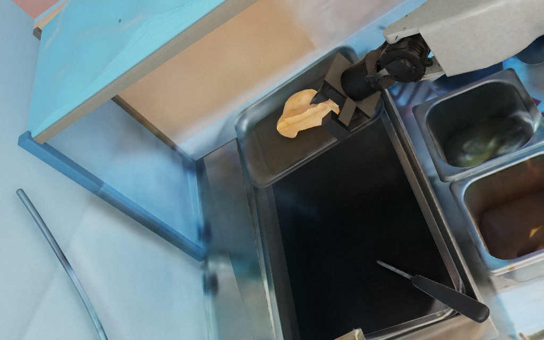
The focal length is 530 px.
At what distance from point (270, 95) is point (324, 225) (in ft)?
0.952

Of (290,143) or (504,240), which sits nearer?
(504,240)

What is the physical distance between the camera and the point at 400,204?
905 millimetres

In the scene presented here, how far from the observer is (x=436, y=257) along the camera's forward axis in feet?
2.716

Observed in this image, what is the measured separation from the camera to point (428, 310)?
0.794 m

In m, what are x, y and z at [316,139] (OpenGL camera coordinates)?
(0.082, 0.056, -0.973)

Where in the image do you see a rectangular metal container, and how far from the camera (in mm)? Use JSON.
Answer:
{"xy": [483, 121], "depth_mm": 947}

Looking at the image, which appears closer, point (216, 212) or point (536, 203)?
point (536, 203)

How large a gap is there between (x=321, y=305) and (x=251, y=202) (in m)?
0.234

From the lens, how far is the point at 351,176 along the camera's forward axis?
0.984m

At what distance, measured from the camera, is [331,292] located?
88.6cm

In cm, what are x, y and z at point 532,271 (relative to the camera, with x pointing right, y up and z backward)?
(38.4, -15.0, -77.7)

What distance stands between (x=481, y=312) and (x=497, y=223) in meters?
0.239

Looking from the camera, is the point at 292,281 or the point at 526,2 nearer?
the point at 526,2

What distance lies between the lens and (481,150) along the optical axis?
919 millimetres

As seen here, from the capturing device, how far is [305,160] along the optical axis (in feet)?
3.053

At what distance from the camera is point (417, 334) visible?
72.3cm

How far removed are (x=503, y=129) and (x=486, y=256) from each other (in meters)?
0.286
